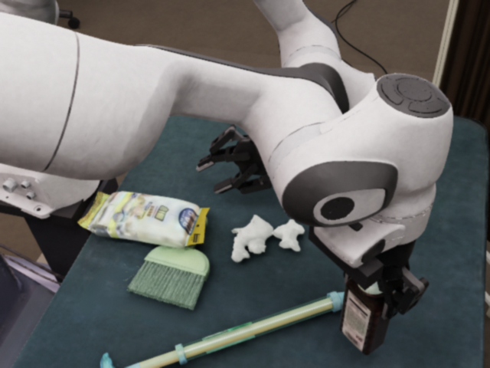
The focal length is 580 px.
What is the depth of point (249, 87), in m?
0.582
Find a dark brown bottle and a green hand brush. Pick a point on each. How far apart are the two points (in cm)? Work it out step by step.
Dark brown bottle: pixel (367, 336), depth: about 80.2 cm
Green hand brush: pixel (178, 271), depth: about 101.3 cm
Gap in the image plane: about 28.8 cm
Depth gap = 101.3 - 80.2 = 21.1 cm
Distance = sqrt(gap in the image plane^2 + depth gap^2) = sqrt(28.8^2 + 21.1^2) = 35.7 cm
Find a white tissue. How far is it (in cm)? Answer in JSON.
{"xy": [260, 225], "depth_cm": 105.9}
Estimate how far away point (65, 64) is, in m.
0.399
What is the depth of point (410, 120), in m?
0.514
